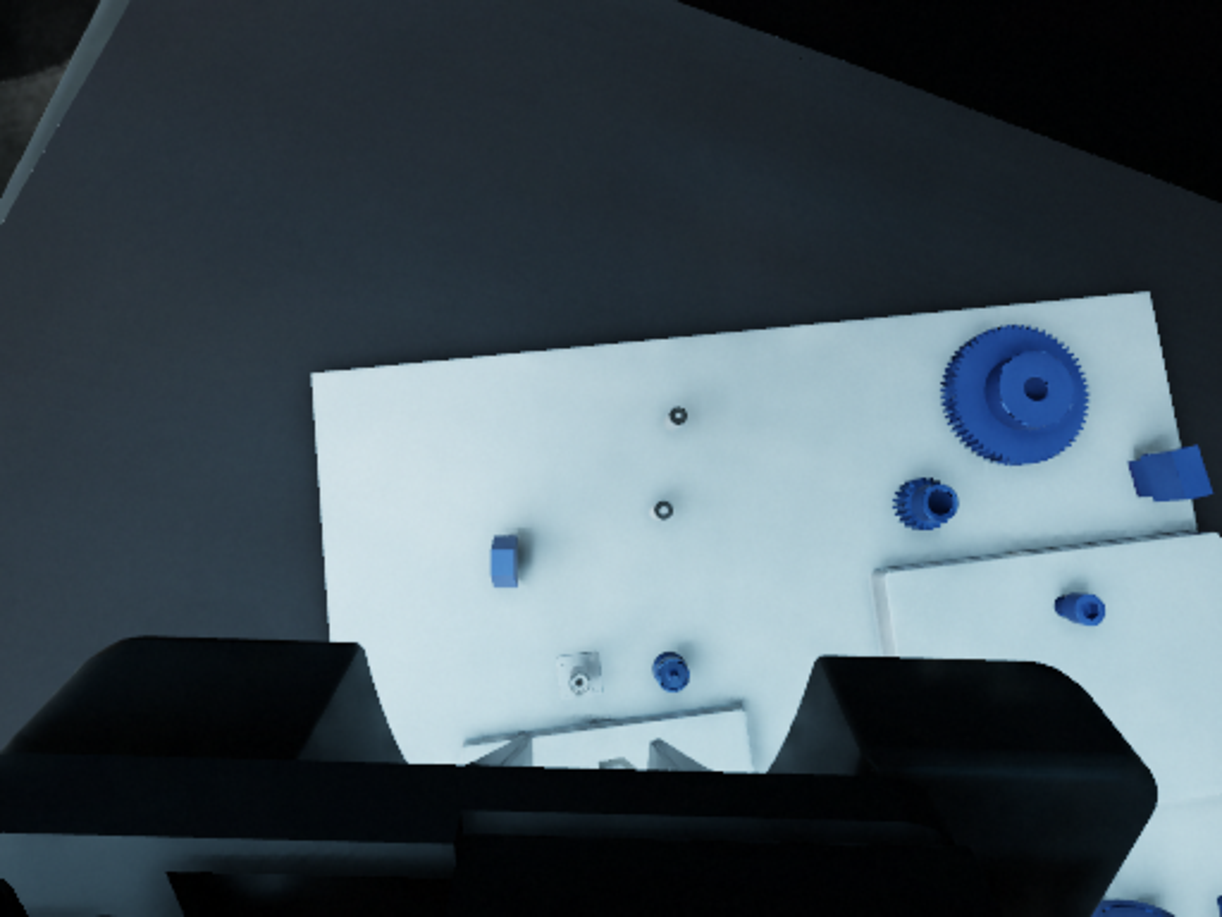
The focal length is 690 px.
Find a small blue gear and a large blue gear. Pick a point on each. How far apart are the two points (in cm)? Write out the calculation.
Small blue gear: at (927, 493), depth ≈ 28.6 cm
Large blue gear: at (998, 411), depth ≈ 29.8 cm
Gap in the image plane ≈ 5.0 cm
Depth gap = 29.8 − 28.6 = 1.2 cm
Total distance = √(gap in the image plane² + depth gap²) = √(5.0² + 1.2²) = 5.1 cm
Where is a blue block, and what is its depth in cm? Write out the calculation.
Position in the image: (502, 555)
Edges: (503, 534), (503, 586)
Size in the image = 586 − 534 = 52 px
True size ≈ 2.1 cm
Depth = focal length × true size / size in the image = 690 × 2.1 / 52 = 27.9 cm
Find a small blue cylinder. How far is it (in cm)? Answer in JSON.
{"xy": [1094, 614], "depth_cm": 27.8}
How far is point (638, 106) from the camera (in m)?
0.327
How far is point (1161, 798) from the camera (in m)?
0.284
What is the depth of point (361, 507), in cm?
29.4
